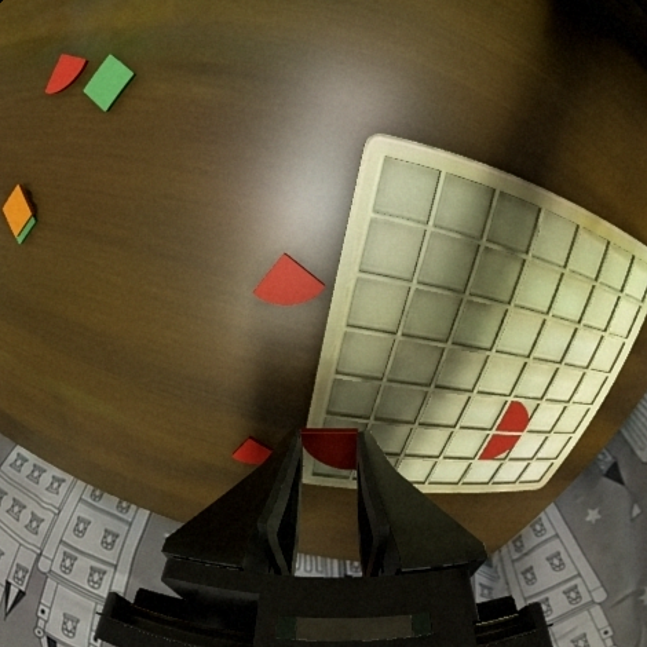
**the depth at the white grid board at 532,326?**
6.5 inches

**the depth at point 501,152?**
5.1 inches

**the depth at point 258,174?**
5.6 inches

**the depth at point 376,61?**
4.6 inches

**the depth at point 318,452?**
5.3 inches

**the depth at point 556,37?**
3.8 inches

